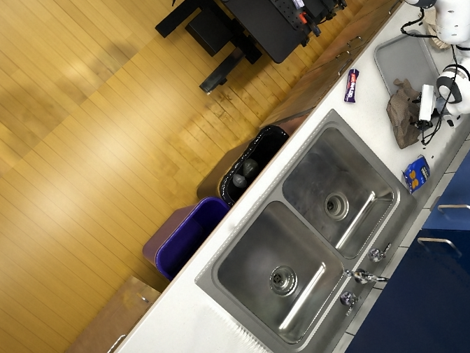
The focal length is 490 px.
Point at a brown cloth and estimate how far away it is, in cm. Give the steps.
Location: (406, 113)
Edges: (402, 82), (403, 148)
Apparent size = √((403 - 402)² + (148 - 82)²) = 66 px
Physical size ≈ 28.0 cm
Depth = focal length × physical size / apparent size = 490 × 28.0 / 66 = 207.9 cm
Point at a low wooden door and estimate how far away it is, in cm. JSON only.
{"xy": [295, 108], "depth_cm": 229.1}
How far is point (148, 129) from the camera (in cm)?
242.8
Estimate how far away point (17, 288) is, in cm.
210.1
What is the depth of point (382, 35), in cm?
205.6
